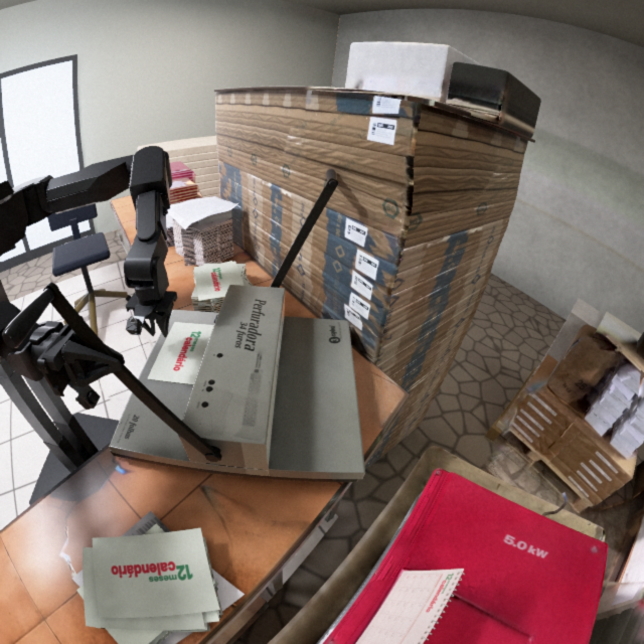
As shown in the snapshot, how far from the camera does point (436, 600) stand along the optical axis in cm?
30.6

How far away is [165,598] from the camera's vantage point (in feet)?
1.082

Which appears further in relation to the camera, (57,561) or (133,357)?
(133,357)

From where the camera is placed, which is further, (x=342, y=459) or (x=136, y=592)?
(x=342, y=459)

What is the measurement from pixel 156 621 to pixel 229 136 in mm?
1324

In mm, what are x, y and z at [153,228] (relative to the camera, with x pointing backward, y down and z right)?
(-579, -183, -332)

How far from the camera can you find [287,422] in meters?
0.605

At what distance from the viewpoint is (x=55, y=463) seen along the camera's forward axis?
108.3 cm

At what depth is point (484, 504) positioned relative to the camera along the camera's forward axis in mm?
515

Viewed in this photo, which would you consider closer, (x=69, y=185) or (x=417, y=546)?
(x=417, y=546)

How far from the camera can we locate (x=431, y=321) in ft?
3.177

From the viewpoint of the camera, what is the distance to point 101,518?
17.15 inches

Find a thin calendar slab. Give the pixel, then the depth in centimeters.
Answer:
(210, 276), 98.0 centimeters

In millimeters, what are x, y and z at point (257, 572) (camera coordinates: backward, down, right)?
(-425, 405, -105)

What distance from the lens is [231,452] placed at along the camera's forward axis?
48.7 centimetres

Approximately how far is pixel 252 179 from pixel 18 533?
3.825 feet

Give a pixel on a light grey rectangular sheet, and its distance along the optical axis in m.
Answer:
(228, 598), 0.378 m

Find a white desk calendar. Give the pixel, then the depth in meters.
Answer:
(415, 621), 0.293 meters

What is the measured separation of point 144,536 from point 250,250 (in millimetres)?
1030

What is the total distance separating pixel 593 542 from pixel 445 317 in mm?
799
